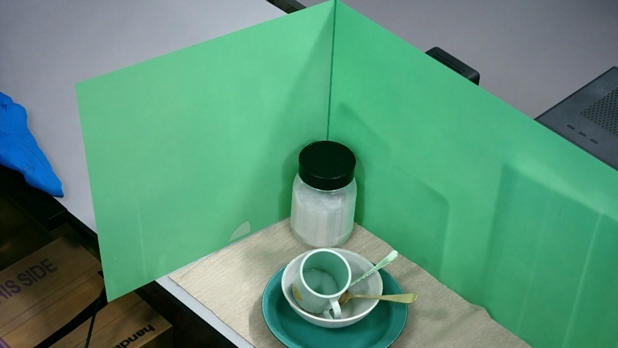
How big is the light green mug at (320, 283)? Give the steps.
True size ≈ 11.5 cm
Opposite edges: (313, 313), (330, 249)
Size in pixels = √((330 − 313)² + (313 − 249)²) = 66 px
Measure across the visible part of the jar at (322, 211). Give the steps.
True size ≈ 11.2 cm
Opposite edges: (291, 208), (354, 214)
Size in pixels = √((354 − 291)² + (214 − 208)²) = 63 px
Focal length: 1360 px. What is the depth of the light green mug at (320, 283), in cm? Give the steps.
Depth = focal length × true size ÷ size in pixels = 1360 × 11.5 ÷ 66 = 237.0 cm
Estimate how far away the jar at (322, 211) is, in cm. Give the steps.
Depth = focal length × true size ÷ size in pixels = 1360 × 11.2 ÷ 63 = 241.8 cm
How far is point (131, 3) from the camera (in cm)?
298.3
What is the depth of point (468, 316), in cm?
233.0
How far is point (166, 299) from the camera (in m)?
2.643
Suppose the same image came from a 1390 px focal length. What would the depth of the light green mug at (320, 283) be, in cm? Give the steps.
Depth = focal length × true size ÷ size in pixels = 1390 × 11.5 ÷ 66 = 242.2 cm
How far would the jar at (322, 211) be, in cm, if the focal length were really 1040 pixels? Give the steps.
Depth = focal length × true size ÷ size in pixels = 1040 × 11.2 ÷ 63 = 184.9 cm
